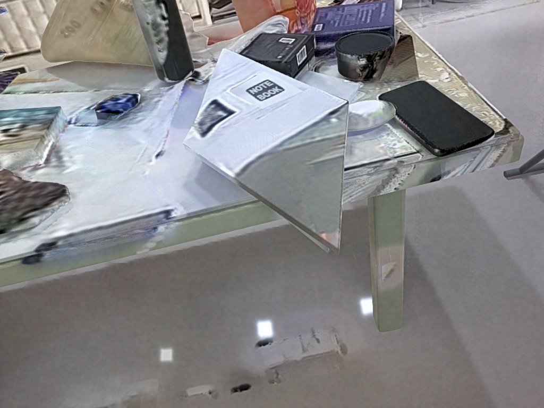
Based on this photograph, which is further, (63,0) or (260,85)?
(63,0)

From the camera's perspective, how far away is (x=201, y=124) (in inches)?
26.12

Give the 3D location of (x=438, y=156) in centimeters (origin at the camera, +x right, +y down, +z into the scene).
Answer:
(20.9, -6.0, 58.5)

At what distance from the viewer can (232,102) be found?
2.257 feet

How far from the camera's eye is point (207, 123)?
26.06 inches

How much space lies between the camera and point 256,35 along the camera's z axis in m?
0.856

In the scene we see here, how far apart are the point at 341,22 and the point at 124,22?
0.411 metres

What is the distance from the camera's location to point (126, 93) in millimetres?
835

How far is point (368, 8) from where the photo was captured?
0.855 meters

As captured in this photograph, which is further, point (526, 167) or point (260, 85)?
point (526, 167)

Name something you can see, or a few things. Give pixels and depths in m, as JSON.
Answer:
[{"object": "dark phone", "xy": [428, 112], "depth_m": 0.639}, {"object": "black bottle", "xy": [175, 68], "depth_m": 0.839}, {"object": "black round tin", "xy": [351, 56], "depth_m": 0.740}, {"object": "white book", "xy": [268, 134], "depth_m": 0.609}]

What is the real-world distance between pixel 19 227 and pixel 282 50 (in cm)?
48.6

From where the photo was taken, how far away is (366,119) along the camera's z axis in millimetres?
641

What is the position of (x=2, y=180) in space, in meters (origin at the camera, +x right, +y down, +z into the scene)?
(-0.408, -0.036, 0.704)

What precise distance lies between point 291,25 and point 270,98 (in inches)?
11.71

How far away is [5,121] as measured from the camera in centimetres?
81.1

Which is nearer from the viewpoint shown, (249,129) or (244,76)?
(249,129)

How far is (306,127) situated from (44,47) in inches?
28.32
